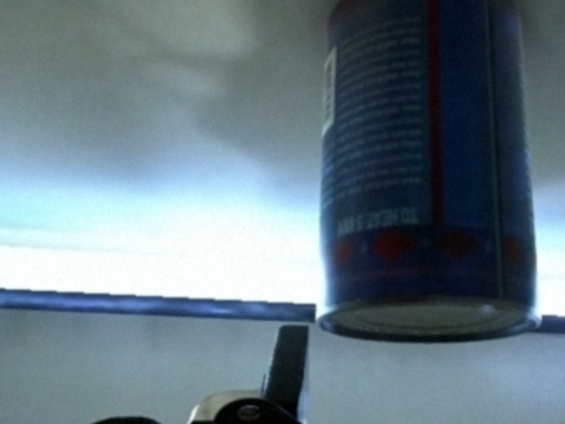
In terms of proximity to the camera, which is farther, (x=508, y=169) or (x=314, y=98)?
(x=314, y=98)

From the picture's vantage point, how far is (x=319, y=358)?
1.786ft

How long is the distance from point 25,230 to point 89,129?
209 mm

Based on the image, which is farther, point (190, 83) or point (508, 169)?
point (190, 83)

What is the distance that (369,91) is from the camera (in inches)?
8.39

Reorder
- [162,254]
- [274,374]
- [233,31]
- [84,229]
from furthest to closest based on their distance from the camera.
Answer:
[162,254] > [84,229] > [233,31] > [274,374]

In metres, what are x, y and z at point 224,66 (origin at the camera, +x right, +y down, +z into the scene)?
(-0.024, -0.062, 0.289)

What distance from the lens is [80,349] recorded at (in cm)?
53.4

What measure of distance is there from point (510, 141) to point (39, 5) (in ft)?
0.582

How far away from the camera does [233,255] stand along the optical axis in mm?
572

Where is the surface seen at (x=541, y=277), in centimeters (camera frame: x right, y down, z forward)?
(23.9, 6.0, 59.5)

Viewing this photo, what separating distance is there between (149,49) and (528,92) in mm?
164

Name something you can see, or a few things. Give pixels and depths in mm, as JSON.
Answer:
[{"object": "cylindrical can", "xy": [402, 42], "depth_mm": 212}]

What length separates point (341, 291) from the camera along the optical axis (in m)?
0.199

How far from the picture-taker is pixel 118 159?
39.1 centimetres

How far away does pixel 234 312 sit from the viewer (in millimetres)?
548

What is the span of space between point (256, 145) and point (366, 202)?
169 millimetres

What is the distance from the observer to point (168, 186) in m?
0.427
